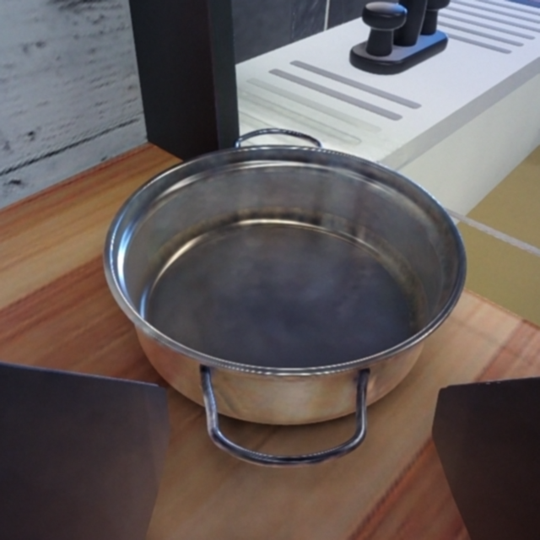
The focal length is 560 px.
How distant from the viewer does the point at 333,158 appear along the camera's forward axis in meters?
0.18

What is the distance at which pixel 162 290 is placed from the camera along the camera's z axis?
173mm

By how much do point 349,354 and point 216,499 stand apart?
0.177 feet

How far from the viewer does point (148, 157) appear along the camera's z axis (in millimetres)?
237

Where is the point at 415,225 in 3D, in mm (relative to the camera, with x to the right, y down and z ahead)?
(44, -14, 170)

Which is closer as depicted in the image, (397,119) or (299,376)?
(299,376)

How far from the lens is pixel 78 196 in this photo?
0.21 m

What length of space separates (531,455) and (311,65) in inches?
11.22

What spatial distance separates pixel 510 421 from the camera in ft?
0.24

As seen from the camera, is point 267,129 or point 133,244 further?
point 267,129

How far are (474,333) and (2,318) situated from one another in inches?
5.51

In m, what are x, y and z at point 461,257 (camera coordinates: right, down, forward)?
(0.050, -0.003, 0.144)

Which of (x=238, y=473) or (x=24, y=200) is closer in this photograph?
(x=238, y=473)

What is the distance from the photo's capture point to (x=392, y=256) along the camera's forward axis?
0.18 m

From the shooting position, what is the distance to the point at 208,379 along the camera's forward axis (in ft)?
0.39

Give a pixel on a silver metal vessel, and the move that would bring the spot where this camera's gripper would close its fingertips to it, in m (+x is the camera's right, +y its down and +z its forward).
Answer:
[295, 310], offset (0.002, -0.014, 0.064)

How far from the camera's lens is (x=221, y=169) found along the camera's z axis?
0.18 metres

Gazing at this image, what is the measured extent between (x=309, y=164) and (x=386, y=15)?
148mm
